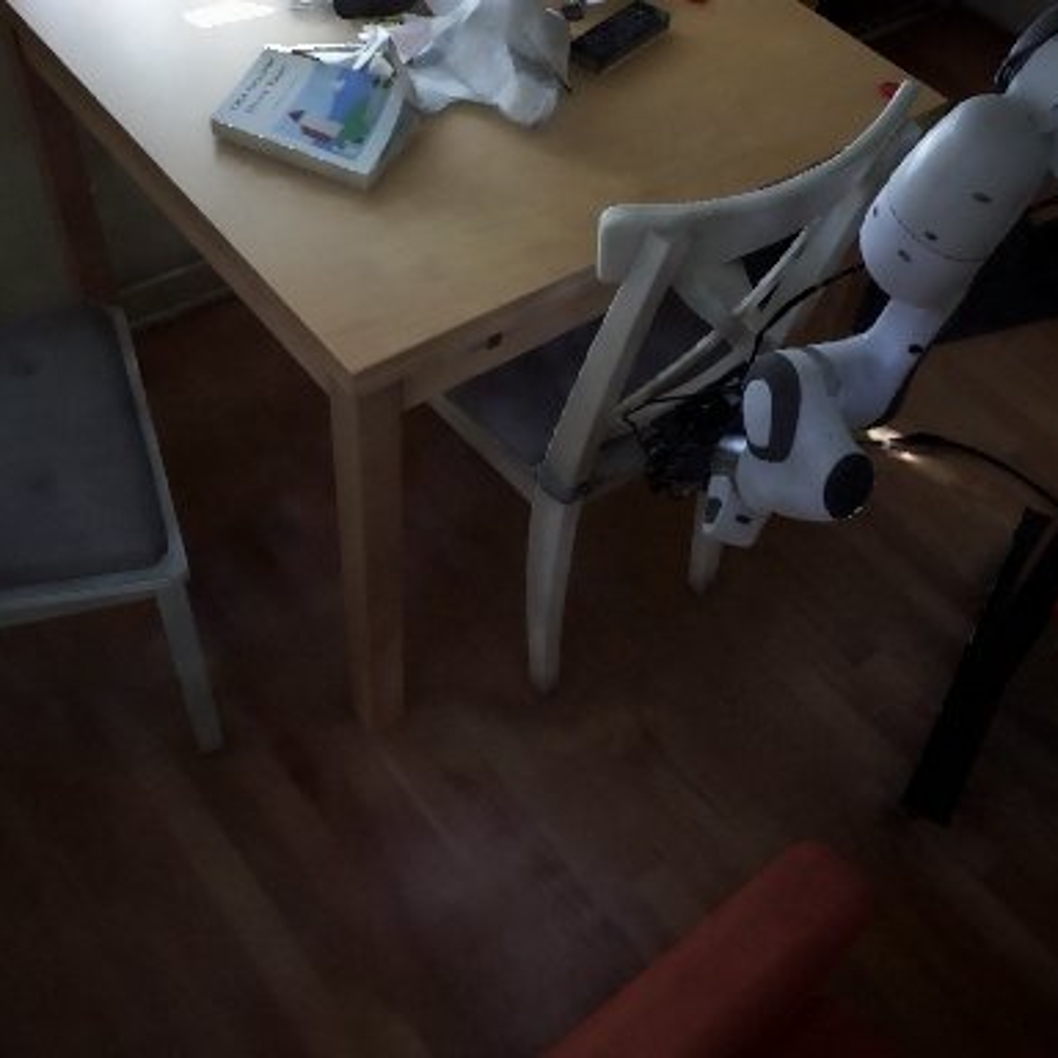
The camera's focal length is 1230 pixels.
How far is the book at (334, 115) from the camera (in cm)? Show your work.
True span ≈ 20.3 cm
Edge pixels: (240, 81), (407, 142)
Span in pixels = √((407 − 240)² + (142 − 81)²) = 178 px
Distance = focal length × true span ÷ span in pixels = 1230 × 20.3 ÷ 178 = 140.3 cm
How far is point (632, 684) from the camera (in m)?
1.856
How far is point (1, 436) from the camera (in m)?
1.406
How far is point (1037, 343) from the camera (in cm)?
243.5
